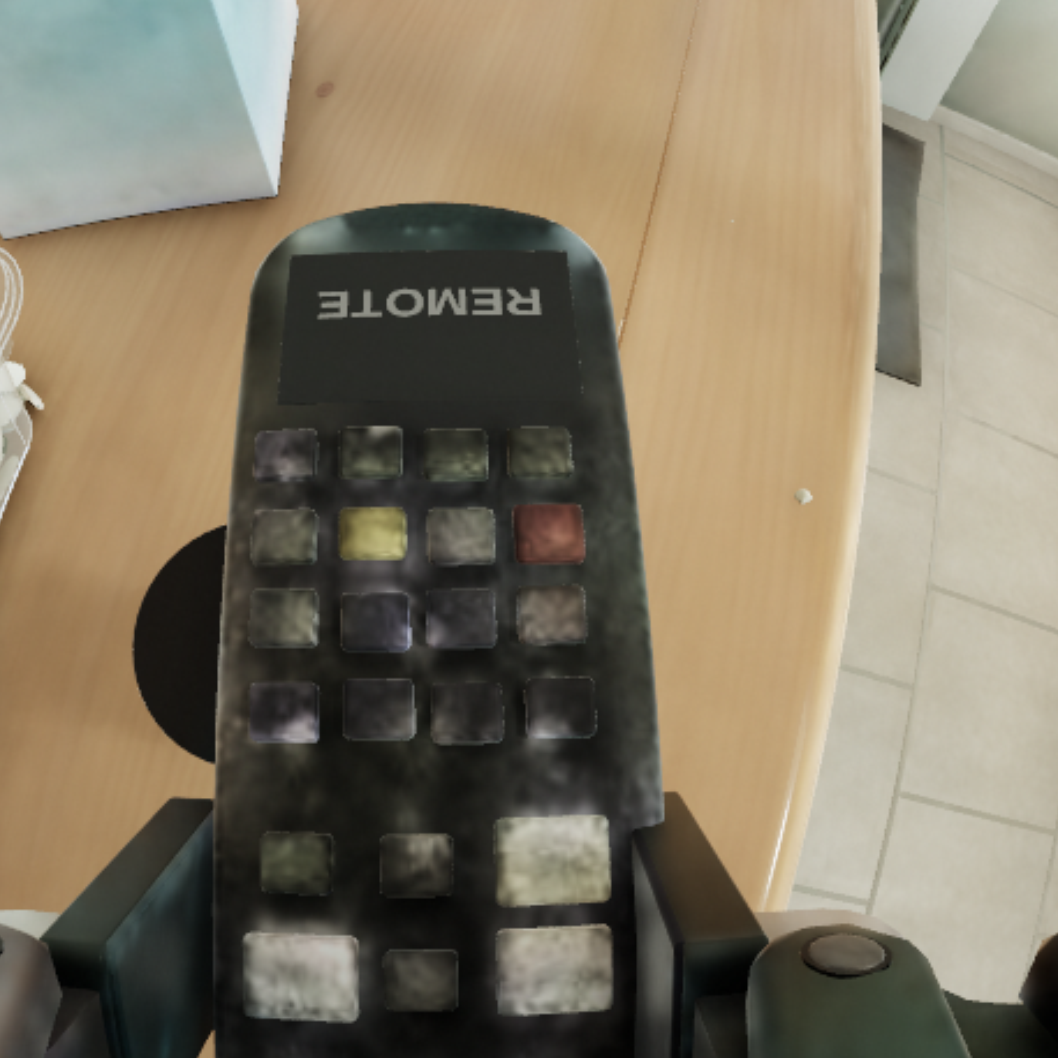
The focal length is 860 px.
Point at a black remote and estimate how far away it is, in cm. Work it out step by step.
Pixel: (503, 563)
Opposite edges: (213, 838), (631, 835)
Size in pixels = sqrt((631 - 213)^2 + (838 - 835)^2) = 418 px
Physical size ≈ 4.0 cm
Depth = focal length * physical size / size in pixels = 860 * 4.0 / 418 = 8.2 cm
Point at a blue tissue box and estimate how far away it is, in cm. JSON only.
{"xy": [10, 3], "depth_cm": 16.9}
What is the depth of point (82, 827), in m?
0.218
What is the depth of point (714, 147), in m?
0.274
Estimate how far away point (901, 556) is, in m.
1.149
